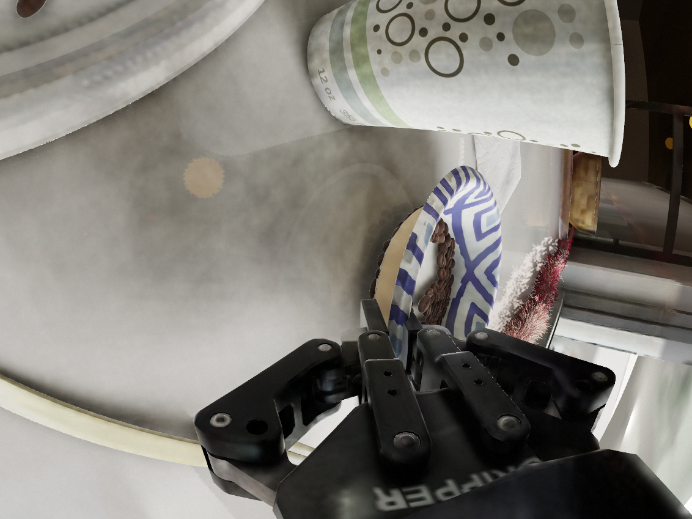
fingertips to the coffee bean at [447, 248]: right 60 millimeters, up 18 millimeters and forward 69 millimeters
